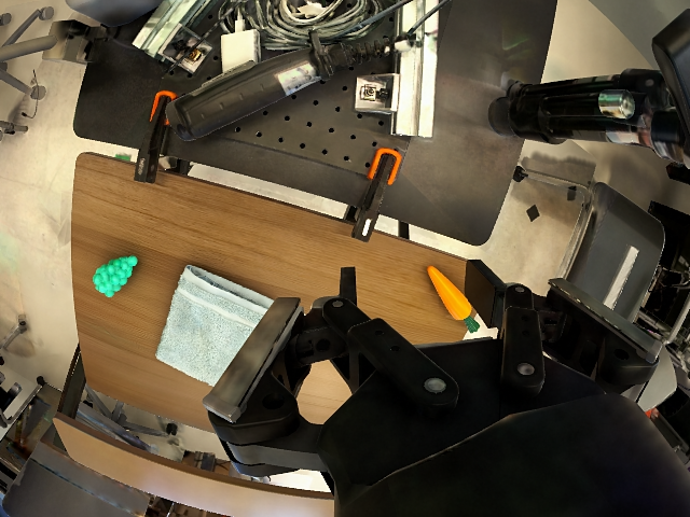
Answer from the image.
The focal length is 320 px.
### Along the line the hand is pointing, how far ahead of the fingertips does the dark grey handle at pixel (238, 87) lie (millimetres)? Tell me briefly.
148 millimetres from the fingertips.

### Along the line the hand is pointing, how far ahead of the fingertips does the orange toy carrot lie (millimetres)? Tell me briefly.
207 millimetres from the fingertips.

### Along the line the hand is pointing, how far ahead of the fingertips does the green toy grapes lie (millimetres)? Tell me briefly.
154 millimetres from the fingertips.

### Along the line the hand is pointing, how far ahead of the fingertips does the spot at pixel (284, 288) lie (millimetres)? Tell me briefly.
214 millimetres from the fingertips.

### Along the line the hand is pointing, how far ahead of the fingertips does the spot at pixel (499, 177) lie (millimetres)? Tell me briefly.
236 millimetres from the fingertips.

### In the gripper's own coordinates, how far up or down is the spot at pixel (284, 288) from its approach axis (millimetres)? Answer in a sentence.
Move the gripper 116 millimetres down.

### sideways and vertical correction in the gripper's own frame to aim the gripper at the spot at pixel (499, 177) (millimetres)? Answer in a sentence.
Shift 167 millimetres right and 33 millimetres up.

